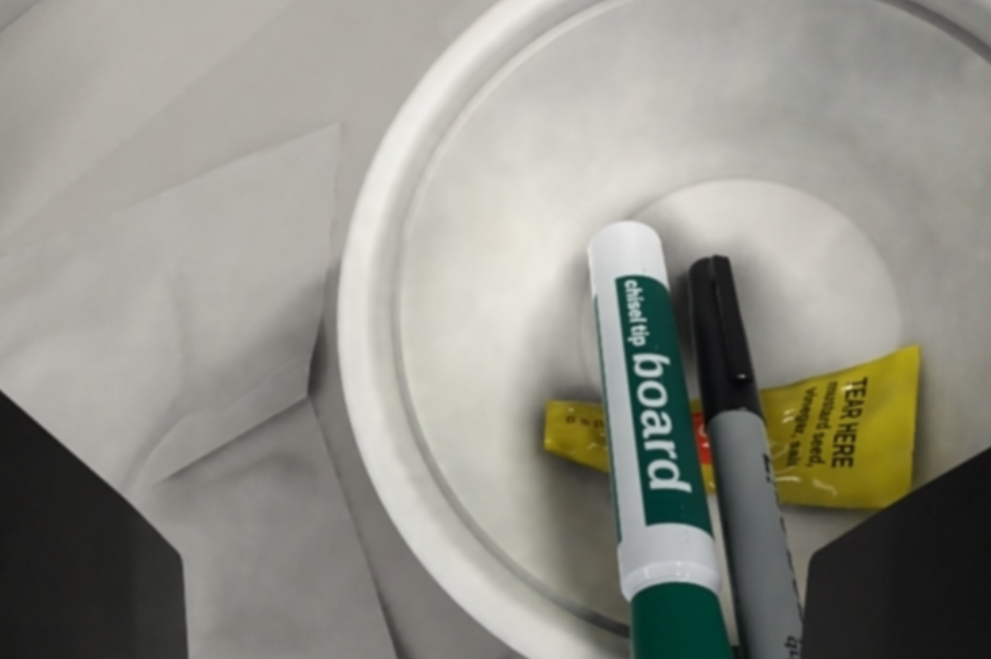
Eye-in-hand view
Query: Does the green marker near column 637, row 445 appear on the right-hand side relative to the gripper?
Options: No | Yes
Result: Yes
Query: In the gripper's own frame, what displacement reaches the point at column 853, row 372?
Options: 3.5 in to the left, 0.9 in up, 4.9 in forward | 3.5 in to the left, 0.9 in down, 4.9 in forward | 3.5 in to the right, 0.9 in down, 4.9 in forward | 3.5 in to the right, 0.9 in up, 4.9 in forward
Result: 3.5 in to the right, 0.9 in down, 4.9 in forward
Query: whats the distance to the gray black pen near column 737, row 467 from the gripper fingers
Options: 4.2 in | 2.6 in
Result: 4.2 in
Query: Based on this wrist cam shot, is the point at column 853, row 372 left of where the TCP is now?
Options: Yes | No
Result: No
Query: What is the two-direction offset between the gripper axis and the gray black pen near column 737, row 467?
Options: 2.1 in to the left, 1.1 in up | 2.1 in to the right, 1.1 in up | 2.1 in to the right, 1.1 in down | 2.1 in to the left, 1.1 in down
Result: 2.1 in to the right, 1.1 in down
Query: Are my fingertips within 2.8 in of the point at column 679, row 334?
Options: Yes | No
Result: No
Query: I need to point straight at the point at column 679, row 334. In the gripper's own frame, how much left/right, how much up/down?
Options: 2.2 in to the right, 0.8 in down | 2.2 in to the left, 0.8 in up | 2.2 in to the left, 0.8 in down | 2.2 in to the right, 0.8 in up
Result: 2.2 in to the right, 0.8 in down
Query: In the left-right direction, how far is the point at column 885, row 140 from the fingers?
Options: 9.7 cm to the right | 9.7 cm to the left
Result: 9.7 cm to the right
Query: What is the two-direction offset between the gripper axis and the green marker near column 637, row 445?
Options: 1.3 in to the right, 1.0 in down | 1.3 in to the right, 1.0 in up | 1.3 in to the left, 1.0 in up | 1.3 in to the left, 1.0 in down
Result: 1.3 in to the right, 1.0 in down
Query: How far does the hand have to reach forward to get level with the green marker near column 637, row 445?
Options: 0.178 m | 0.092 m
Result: 0.092 m
